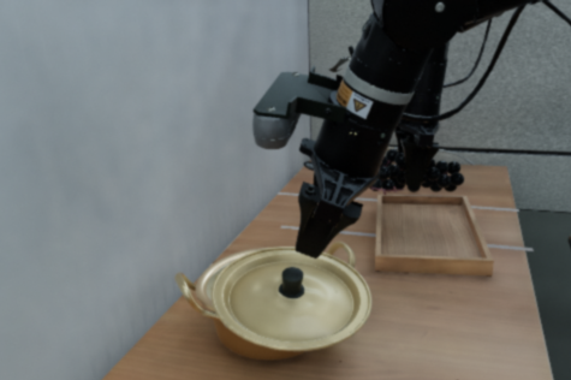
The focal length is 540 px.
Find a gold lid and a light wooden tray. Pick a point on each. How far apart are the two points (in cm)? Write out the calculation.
Gold lid: at (289, 314), depth ~ 54.1 cm
Light wooden tray: at (448, 220), depth ~ 90.5 cm
Difference across the image ~ 28.7 cm
Depth difference = 90.5 - 54.1 = 36.4 cm
Distance = sqrt(difference across the image**2 + depth difference**2) = sqrt(28.7**2 + 36.4**2) = 46.4 cm
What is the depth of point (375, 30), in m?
0.399
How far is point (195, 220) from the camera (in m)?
0.749
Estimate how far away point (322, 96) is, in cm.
46.1
